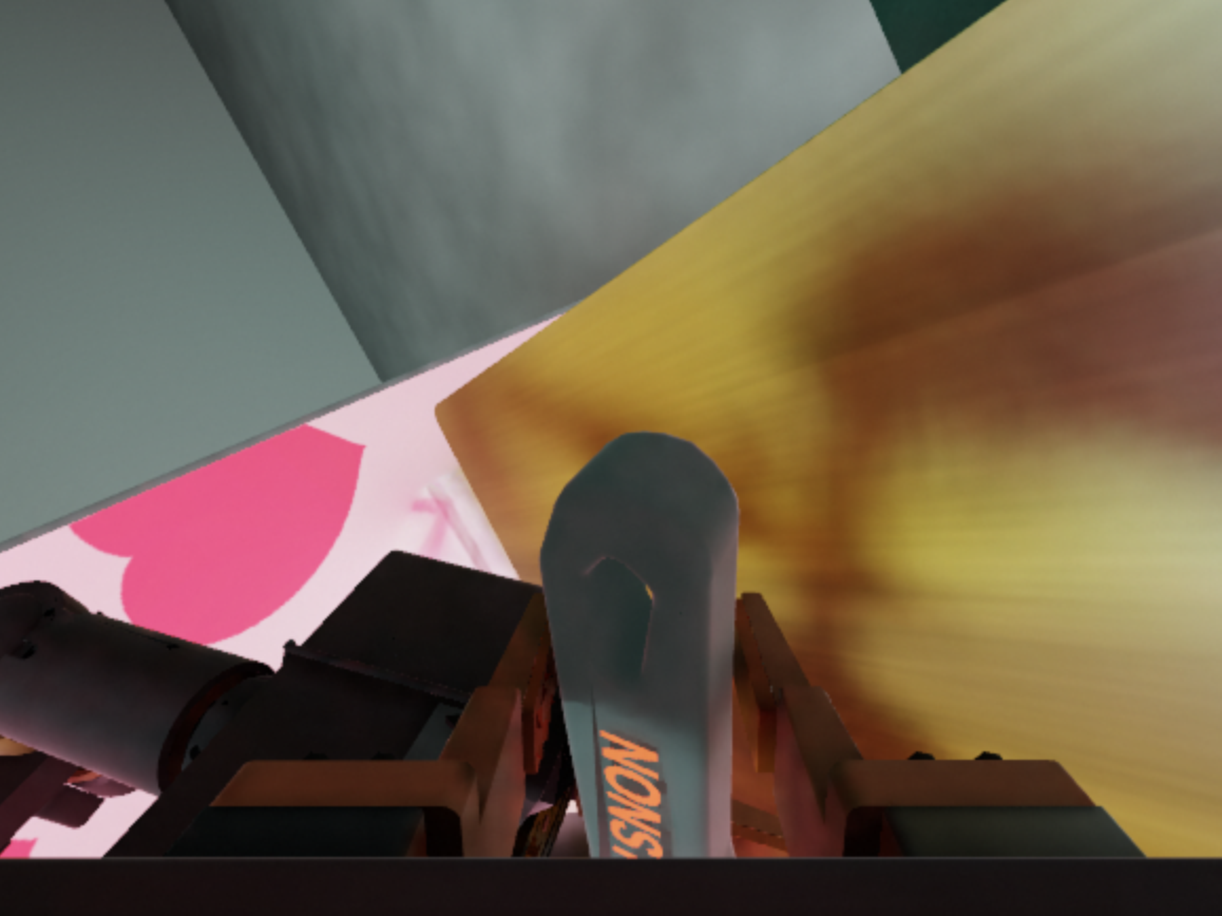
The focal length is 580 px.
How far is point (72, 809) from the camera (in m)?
0.245
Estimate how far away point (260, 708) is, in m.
0.171
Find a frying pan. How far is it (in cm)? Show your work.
Position in the image: (665, 701)
Edge pixels: (552, 643), (733, 643)
Apparent size = 733 - 552 = 181 px
Physical size ≈ 3.2 cm
Depth = focal length · physical size / apparent size = 580 · 3.2 / 181 = 10.3 cm
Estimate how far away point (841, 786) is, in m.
0.065
